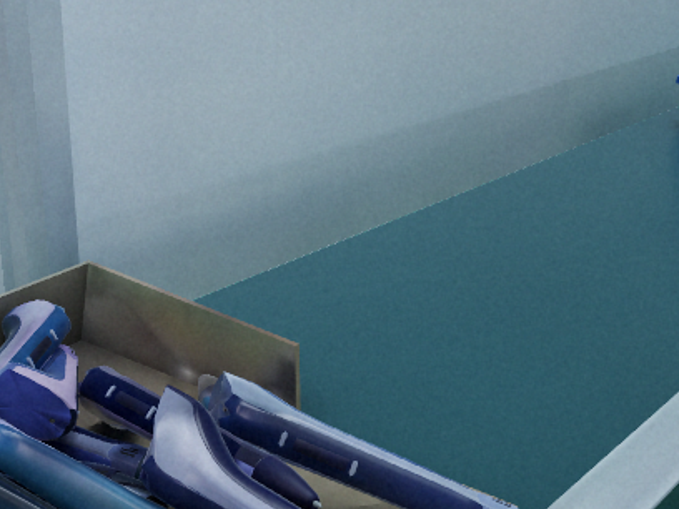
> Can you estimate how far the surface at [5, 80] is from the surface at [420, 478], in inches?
Roughly 65.6 inches
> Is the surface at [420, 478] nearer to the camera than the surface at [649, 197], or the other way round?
The surface at [420, 478]
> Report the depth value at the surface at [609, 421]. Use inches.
Roughly 22.2 inches
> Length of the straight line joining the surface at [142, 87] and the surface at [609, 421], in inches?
Roughly 65.6 inches
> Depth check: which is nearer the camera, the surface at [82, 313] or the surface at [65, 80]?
The surface at [82, 313]
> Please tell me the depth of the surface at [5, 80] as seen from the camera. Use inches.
Roughly 73.2 inches
